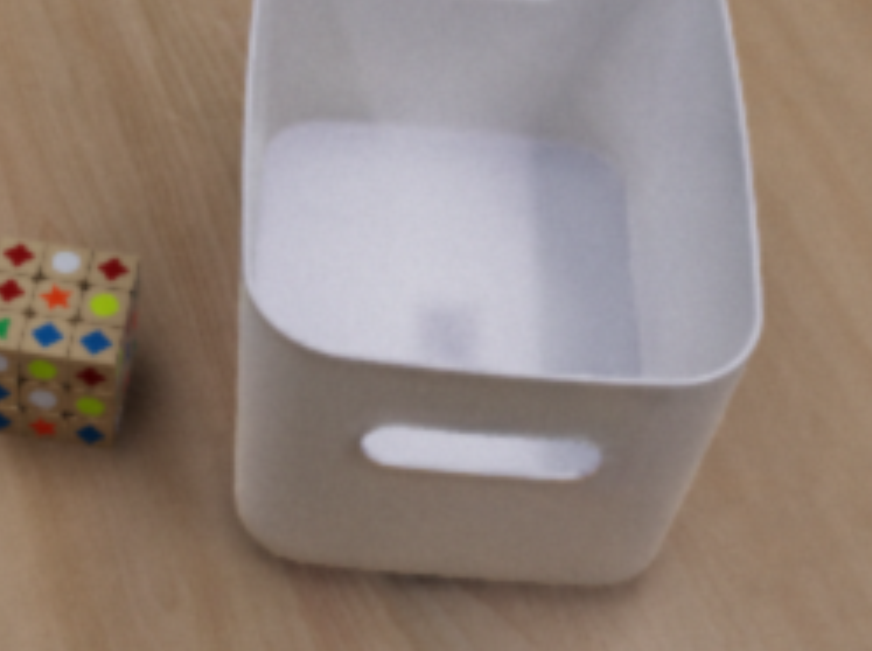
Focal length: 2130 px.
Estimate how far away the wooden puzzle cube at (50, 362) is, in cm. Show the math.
Physical span ≈ 8.0 cm
Opposite edges: (39, 440), (68, 245)
Apparent span = sqrt((68 - 39)^2 + (440 - 245)^2) = 197 px
Depth = focal length * physical span / apparent span = 2130 * 8.0 / 197 = 86.5 cm
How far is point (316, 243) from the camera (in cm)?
92.7
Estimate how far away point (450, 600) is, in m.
0.83
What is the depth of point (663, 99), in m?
0.91
